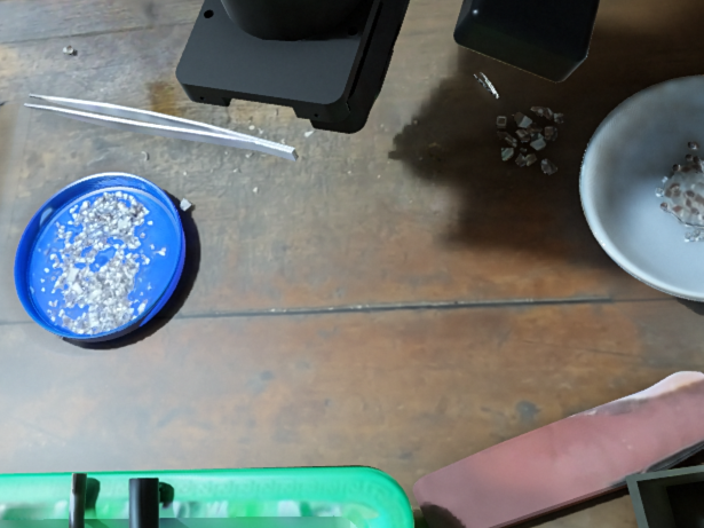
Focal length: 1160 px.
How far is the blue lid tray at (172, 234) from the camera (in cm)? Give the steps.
Physical size ≈ 8.4 cm
Edges: (36, 322), (165, 193)
Size in the image = √((165 - 36)² + (322 - 193)²) = 182 px
Depth = focal length × physical size / size in the image = 1160 × 8.4 / 182 = 53.5 cm
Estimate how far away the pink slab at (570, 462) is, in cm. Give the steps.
Physical size ≈ 3.0 cm
Edges: (554, 422), (585, 500)
Size in the image = √((585 - 554)² + (500 - 422)²) = 84 px
Depth = focal length × physical size / size in the image = 1160 × 3.0 / 84 = 41.4 cm
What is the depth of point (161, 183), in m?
0.560
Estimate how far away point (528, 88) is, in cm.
53.3
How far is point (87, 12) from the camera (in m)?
0.629
